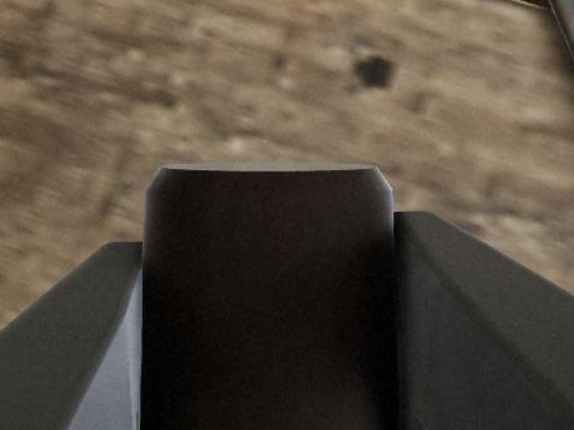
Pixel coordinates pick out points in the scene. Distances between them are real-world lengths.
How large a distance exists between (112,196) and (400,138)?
0.157 feet

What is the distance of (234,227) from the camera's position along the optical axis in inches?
2.59

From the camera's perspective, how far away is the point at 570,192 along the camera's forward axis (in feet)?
0.588

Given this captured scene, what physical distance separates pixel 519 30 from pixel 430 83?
0.016 metres

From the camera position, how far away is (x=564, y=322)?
0.050 m

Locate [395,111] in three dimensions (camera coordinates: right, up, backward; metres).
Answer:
(0.017, 0.017, -0.183)

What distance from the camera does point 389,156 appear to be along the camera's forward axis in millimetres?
182

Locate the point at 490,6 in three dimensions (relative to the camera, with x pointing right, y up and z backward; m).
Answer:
(0.033, 0.034, -0.184)

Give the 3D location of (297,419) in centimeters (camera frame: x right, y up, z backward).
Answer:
(0.1, -1.2, -6.6)

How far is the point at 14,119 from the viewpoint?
7.42 inches

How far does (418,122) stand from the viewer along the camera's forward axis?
183 millimetres

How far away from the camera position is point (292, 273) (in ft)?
0.216

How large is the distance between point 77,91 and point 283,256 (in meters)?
0.129

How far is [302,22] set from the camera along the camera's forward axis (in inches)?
7.34

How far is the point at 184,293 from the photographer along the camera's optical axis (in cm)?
6.7

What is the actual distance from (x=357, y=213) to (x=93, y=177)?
0.124 metres

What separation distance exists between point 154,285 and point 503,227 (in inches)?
4.63
